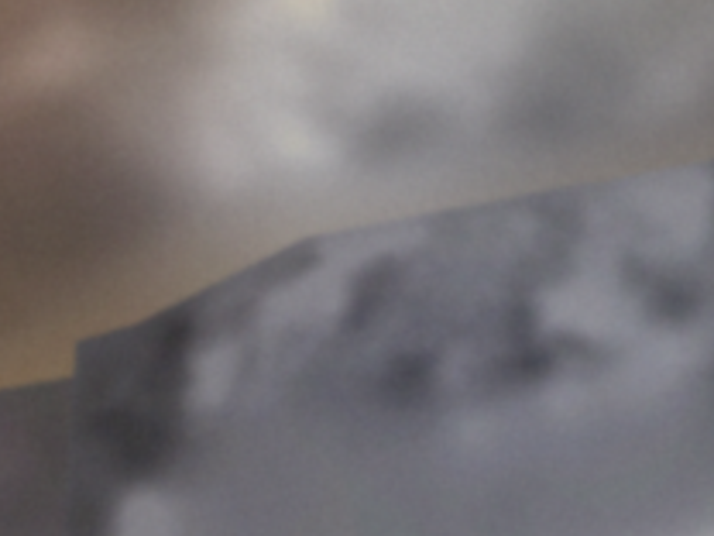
Tell me the distance from the viewpoint to the translucent plastic bag at (420, 534). (Unit: centimeters) Just the number.
60

Say the depth of the spot at (211, 417). (Unit: centimeters) Just the number.
63

Estimate, in the real 3D scene, the distance from the spot at (574, 352) to the translucent plastic bag at (420, 534). (Unit: centimeters) Just the number.
6

